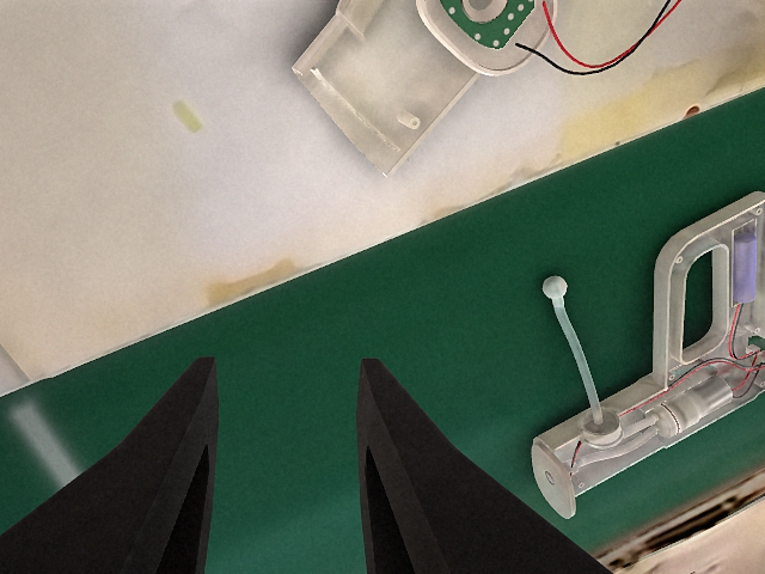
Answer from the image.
distance from fingertips to the surface at (606,319) - 41.1 cm.
the surface at (689,250) lateral offset relative to the gripper - 26.5 cm to the right.
gripper approach offset of the surface at (689,250) - 29.2 cm.
